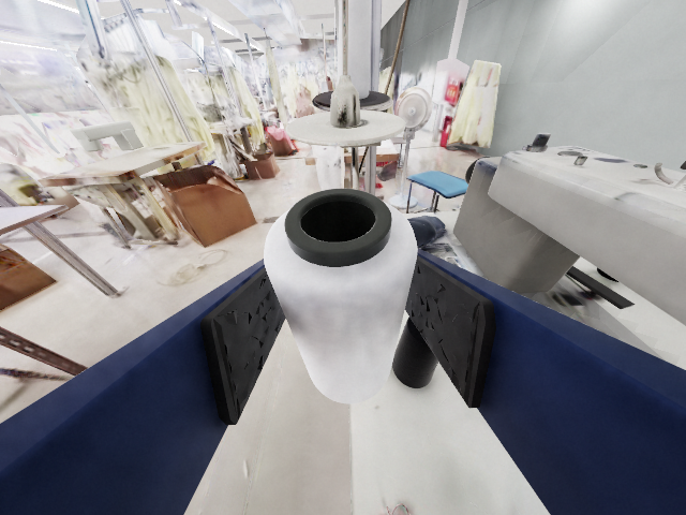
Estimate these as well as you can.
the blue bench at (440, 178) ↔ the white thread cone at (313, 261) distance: 199.1 centimeters
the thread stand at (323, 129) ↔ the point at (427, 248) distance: 36.3 centimeters
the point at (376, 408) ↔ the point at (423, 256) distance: 26.4 centimeters
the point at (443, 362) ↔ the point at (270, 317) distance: 5.2 centimeters
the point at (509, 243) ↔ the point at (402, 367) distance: 27.4 centimeters
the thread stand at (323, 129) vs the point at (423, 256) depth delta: 13.5 centimeters
